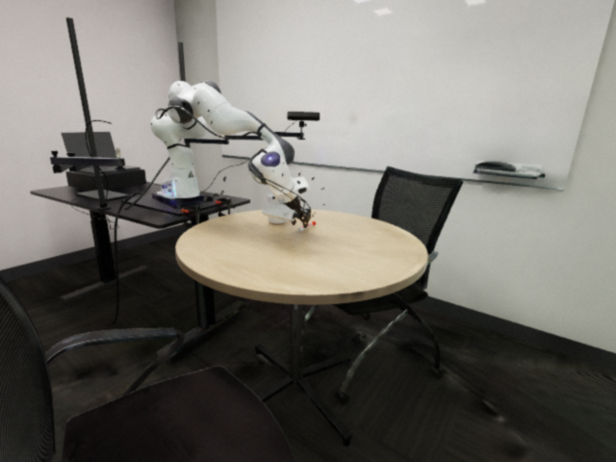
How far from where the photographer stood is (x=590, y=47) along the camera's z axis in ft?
5.17

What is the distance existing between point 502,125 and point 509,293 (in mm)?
916

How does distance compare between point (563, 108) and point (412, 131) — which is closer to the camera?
point (563, 108)

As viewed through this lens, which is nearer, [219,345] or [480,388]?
[480,388]

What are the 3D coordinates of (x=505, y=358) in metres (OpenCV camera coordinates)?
(1.022, 0.663, 1.850)

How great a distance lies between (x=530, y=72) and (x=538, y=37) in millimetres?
151

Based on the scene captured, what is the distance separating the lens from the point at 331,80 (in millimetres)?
2295

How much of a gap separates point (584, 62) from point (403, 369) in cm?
162.0

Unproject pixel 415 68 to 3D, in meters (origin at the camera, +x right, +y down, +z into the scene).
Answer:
(0.604, -0.925, 1.990)

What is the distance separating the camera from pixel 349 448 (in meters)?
1.29

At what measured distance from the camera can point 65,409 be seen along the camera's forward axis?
4.448 ft

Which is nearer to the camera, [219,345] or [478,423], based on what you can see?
[478,423]

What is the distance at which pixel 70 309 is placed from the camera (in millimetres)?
2067

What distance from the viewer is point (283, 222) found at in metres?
1.47

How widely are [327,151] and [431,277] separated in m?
1.10

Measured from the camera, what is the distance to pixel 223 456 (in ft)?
2.38

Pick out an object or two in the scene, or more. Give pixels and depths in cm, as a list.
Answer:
- chair (412, 206): 166.7 cm

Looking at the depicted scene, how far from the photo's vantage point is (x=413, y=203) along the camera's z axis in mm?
1664
